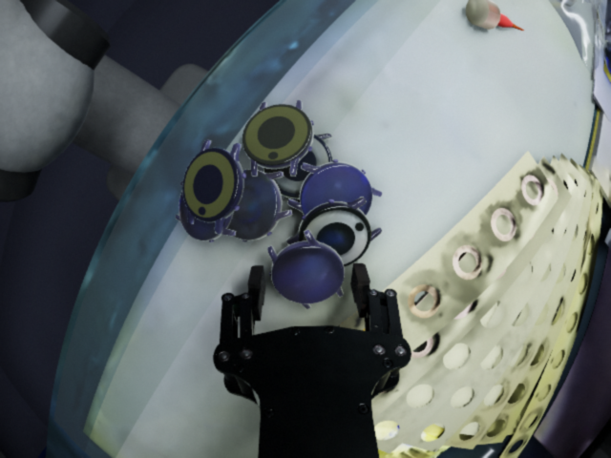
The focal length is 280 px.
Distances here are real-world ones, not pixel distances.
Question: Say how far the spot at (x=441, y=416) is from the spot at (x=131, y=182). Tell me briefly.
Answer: Just about 0.343 m.

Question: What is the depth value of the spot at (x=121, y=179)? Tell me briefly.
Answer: Maybe 0.681 m.

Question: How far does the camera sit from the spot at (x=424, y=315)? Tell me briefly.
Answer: About 0.186 m.

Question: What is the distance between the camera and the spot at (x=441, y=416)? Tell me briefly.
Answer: Estimated at 0.187 m.

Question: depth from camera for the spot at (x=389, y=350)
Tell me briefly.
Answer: I'd estimate 0.113 m.

